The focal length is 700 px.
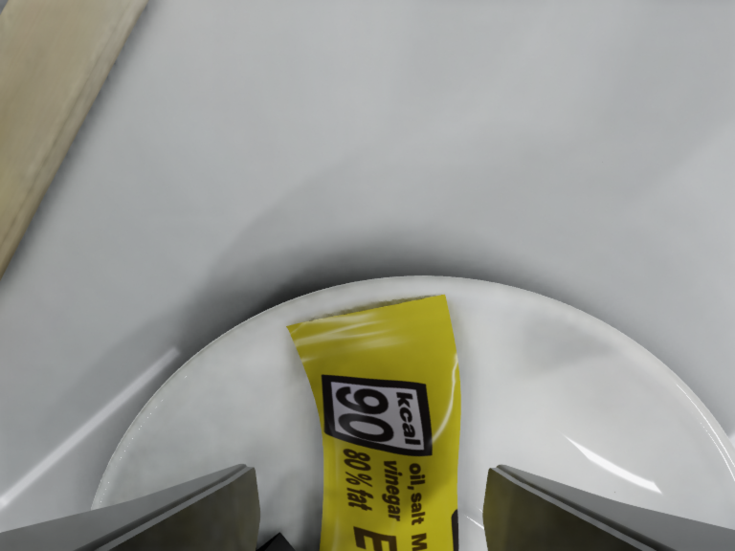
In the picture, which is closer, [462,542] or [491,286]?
[491,286]

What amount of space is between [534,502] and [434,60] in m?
0.08

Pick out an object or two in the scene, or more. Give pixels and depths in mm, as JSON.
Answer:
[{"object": "yellow sachet", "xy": [352, 363], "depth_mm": 117}]

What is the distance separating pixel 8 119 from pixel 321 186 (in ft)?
0.18

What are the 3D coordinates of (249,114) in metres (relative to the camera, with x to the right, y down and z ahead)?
(-0.022, -0.030, 0.130)

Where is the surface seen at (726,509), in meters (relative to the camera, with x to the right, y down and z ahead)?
(0.061, 0.039, 0.118)

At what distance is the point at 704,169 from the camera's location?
0.13 metres

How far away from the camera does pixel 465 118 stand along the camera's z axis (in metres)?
0.13

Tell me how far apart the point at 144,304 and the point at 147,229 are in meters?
0.01

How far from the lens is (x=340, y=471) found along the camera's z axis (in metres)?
0.12

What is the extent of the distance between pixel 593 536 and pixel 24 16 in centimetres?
12.0

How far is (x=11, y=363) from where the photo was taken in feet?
0.45

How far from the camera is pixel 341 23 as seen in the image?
12.7 cm

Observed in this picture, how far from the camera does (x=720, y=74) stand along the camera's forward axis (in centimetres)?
12.5

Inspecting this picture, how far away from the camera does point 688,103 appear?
12.6cm

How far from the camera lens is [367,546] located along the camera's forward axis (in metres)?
0.12
